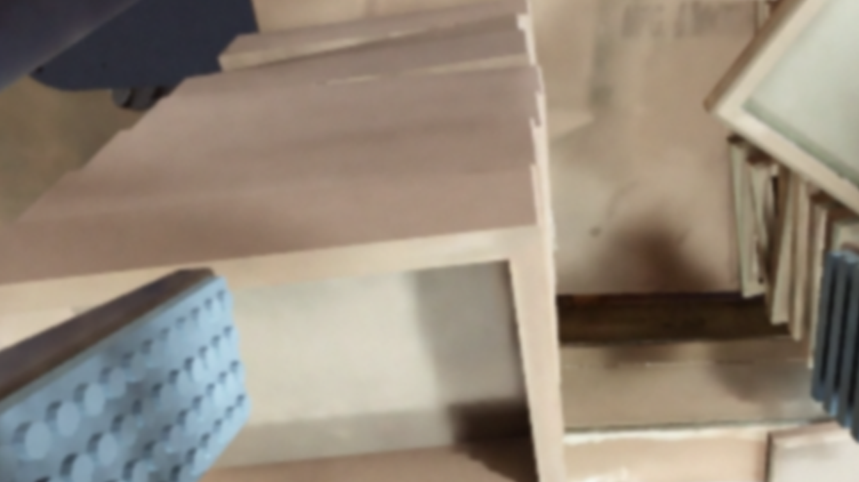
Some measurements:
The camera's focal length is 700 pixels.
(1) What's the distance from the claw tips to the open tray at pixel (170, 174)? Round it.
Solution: About 19 centimetres
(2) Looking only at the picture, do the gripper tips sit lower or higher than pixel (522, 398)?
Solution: Higher
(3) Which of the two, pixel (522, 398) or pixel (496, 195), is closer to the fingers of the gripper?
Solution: Pixel (496, 195)
